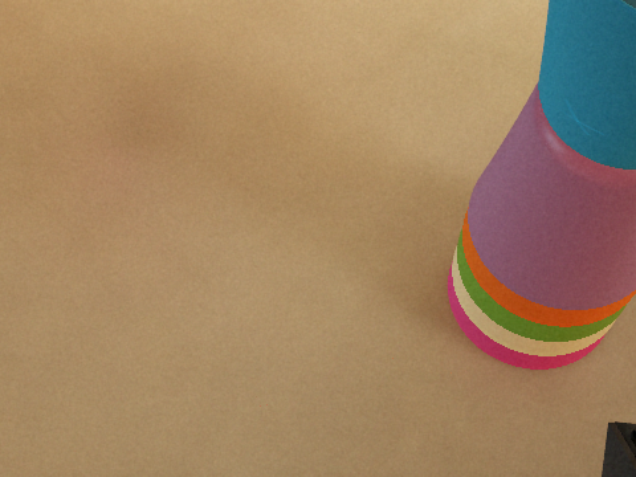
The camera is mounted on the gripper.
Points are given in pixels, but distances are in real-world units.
Q1. How far would I have to move to get from the spot at (634, 473) to the spot at (624, 456) in a straight line?
A1. 4 mm

Q2. Say the depth of the spot at (610, 476).
A: 104 mm
B: 166 mm
C: 40 mm
D: 65 mm
A2. B

Q3. The spot at (634, 473) is how far from the camera?
A: 581 mm
B: 80 mm
C: 155 mm
D: 300 mm
A3. C

Q4. Estimate how far from the lens the spot at (619, 447) is.
A: 276 mm
B: 471 mm
C: 162 mm
A4. C

Q5. What is the distance between the spot at (634, 453) and the spot at (610, 476), measured point to point?
A: 20 mm
B: 10 mm
C: 39 mm
D: 79 mm
A5. B

Q6. Depth to the spot at (624, 456), please.
A: 73 mm
B: 159 mm
A6. B

Q7. Work out how far the spot at (628, 460) is from the camera's viewpoint.
A: 85 mm
B: 46 mm
C: 157 mm
A7. C

